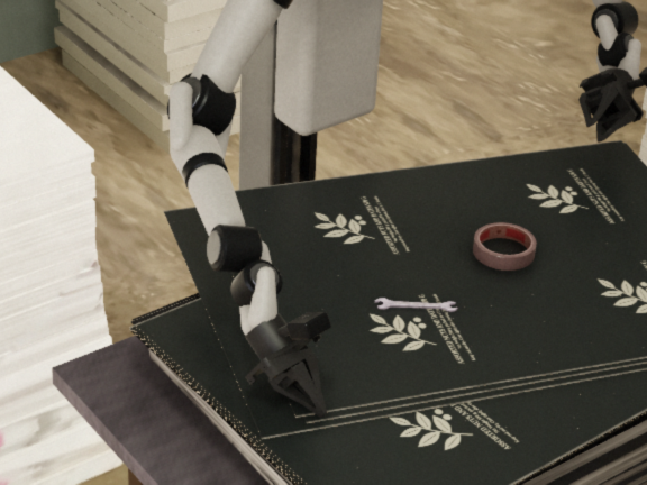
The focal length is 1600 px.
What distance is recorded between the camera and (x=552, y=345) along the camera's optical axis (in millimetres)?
2291

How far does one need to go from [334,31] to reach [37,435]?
108.0 cm

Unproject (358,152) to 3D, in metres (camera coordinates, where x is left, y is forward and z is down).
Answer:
(-0.097, 4.408, -0.248)

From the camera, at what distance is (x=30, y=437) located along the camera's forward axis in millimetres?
3155

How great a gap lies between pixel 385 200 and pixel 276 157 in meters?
0.339

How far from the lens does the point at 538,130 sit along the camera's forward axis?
4.547 metres

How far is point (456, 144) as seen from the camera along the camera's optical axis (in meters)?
4.466

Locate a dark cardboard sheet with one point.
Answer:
[218,296]

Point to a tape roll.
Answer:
(506,231)

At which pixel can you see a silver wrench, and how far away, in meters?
[417,304], 2.347 meters

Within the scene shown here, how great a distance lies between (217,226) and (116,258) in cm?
179.3

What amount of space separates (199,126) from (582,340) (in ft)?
2.081

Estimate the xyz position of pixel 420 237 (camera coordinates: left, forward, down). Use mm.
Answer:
(-151, 2499, -8)

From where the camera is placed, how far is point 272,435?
211.0 cm

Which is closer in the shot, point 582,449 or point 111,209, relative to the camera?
point 582,449

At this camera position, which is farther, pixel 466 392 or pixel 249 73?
pixel 249 73

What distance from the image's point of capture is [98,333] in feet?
10.289

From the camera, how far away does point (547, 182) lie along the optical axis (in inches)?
104.24

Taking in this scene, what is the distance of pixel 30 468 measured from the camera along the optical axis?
3172mm

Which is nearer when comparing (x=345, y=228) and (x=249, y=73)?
(x=345, y=228)
